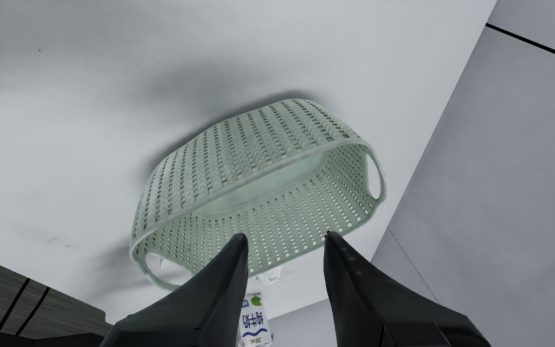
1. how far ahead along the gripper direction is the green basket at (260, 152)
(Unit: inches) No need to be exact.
Approximately 3 inches
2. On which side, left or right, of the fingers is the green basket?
Left
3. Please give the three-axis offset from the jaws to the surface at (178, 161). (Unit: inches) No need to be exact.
Left 4 inches, up 1 inch and forward 4 inches
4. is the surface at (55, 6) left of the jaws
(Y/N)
Y
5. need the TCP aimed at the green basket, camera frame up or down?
Up
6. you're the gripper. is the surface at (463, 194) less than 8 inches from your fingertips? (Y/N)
N
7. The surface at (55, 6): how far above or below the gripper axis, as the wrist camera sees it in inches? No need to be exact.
Up 5 inches
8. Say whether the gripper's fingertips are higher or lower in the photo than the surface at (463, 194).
Lower
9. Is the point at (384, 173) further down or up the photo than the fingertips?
Up
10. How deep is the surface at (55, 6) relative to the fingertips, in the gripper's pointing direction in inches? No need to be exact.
Approximately 3 inches
